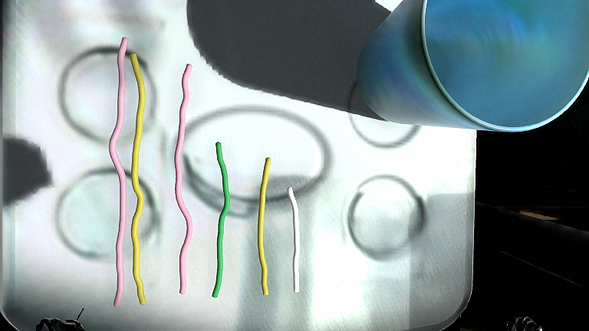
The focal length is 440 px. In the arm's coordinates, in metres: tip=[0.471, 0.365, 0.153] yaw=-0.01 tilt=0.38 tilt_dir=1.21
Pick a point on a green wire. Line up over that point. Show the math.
Green wire: pixel (225, 179)
Where the gripper would land: (260, 235)
Offset right in the image ~ -0.017 m
Offset up in the image ~ 0.029 m
Image right, in the arm's axes = (cos(yaw), sin(yaw)) = (cos(-0.01), sin(-0.01)) = (1.000, -0.010)
Image up, in the arm's axes = (-sin(yaw), cos(yaw)) = (0.010, 1.000)
Move = offset right * image right + offset up * image up = -0.017 * (1.000, -0.010) + 0.029 * (0.010, 1.000) = (-0.017, 0.029) m
New position = tip + move = (0.471, 0.365) + (-0.017, 0.029) = (0.454, 0.394) m
Distance to move = sqrt((-0.017)**2 + 0.029**2) = 0.034 m
Lined up already (within 0.02 m)? 0.034 >= 0.02, so no
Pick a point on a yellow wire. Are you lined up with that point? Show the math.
Yellow wire: pixel (264, 180)
Where the gripper would land: (260, 235)
Offset right in the image ~ 0.003 m
Offset up in the image ~ 0.029 m
Image right, in the arm's axes = (cos(yaw), sin(yaw)) = (cos(-0.01), sin(-0.01)) = (1.000, -0.010)
Image up, in the arm's axes = (-sin(yaw), cos(yaw)) = (0.010, 1.000)
Move = offset right * image right + offset up * image up = 0.003 * (1.000, -0.010) + 0.029 * (0.010, 1.000) = (0.003, 0.029) m
New position = tip + move = (0.471, 0.365) + (0.003, 0.029) = (0.474, 0.394) m
Distance to move = sqrt(0.003**2 + 0.029**2) = 0.029 m
Lined up (within 0.02 m)? 0.029 >= 0.02, so no
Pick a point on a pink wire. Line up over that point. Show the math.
Pink wire: pixel (121, 173)
Where the gripper would land: (260, 235)
Offset right in the image ~ -0.067 m
Offset up in the image ~ 0.032 m
Image right, in the arm's axes = (cos(yaw), sin(yaw)) = (cos(-0.01), sin(-0.01)) = (1.000, -0.010)
Image up, in the arm's axes = (-sin(yaw), cos(yaw)) = (0.010, 1.000)
Move = offset right * image right + offset up * image up = -0.067 * (1.000, -0.010) + 0.032 * (0.010, 1.000) = (-0.067, 0.033) m
New position = tip + move = (0.471, 0.365) + (-0.067, 0.033) = (0.404, 0.398) m
Distance to move = sqrt((-0.067)**2 + 0.033**2) = 0.075 m
Lined up already (within 0.02 m)? 0.075 >= 0.02, so no
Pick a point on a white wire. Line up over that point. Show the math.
White wire: pixel (296, 237)
Where the gripper would land: (260, 235)
Offset right in the image ~ 0.019 m
Offset up in the image ~ -0.001 m
Image right, in the arm's axes = (cos(yaw), sin(yaw)) = (cos(-0.01), sin(-0.01)) = (1.000, -0.010)
Image up, in the arm's axes = (-sin(yaw), cos(yaw)) = (0.010, 1.000)
Move = offset right * image right + offset up * image up = 0.019 * (1.000, -0.010) + (-0.001) * (0.010, 1.000) = (0.019, -0.001) m
New position = tip + move = (0.471, 0.365) + (0.019, -0.001) = (0.490, 0.364) m
Distance to move = sqrt(0.019**2 + (-0.001)**2) = 0.019 m
Lined up already (within 0.02 m)? 0.019 < 0.02, so yes
